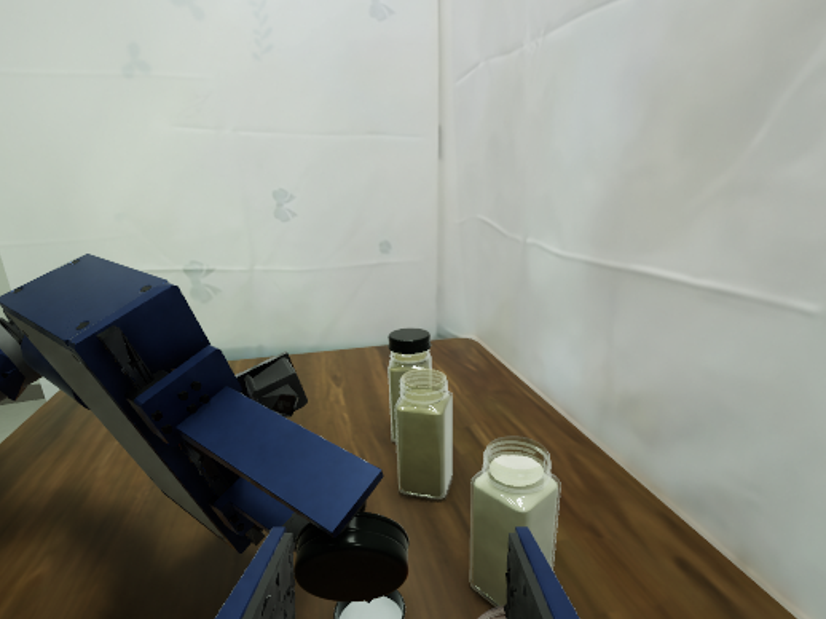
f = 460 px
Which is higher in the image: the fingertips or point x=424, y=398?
Point x=424, y=398.

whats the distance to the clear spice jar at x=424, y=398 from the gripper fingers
222 mm.

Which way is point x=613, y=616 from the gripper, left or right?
Right.

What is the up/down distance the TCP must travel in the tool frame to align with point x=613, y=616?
Down 117 mm.

